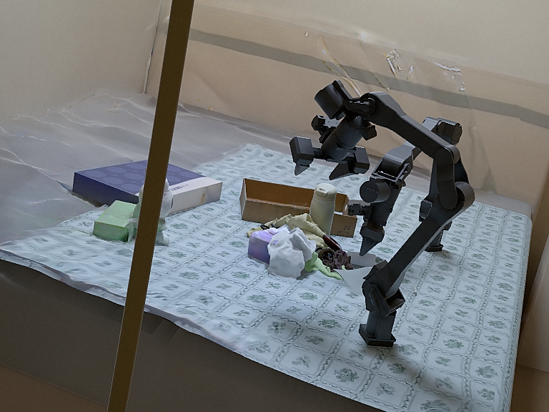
How far is the cream bottle at pixel (322,214) located from the small green carton at pixel (104,228)? Answer in meters. Reply in plain English. Roughly 0.59 meters in a straight line.
point (141,51) vs the cream bottle at pixel (322,214), which is further away
Reply in plain English. It would be point (141,51).
Need depth of point (137,398) from the camera. Answer in meters. Reply in plain English. It's about 1.69 meters away.
Is the camera closer to the dark crumpled cloth at pixel (341,257) than to point (268,143)? Yes
Give the depth of the white crumpled cloth at pixel (283,252) relative to the camera. Answer in meters. Reply in plain English. Roughly 2.01 meters from the viewpoint.
What's the camera depth reading for the small green carton at pixel (104,228)? Answer in meters. Reply in plain English. Looks like 2.01 meters.
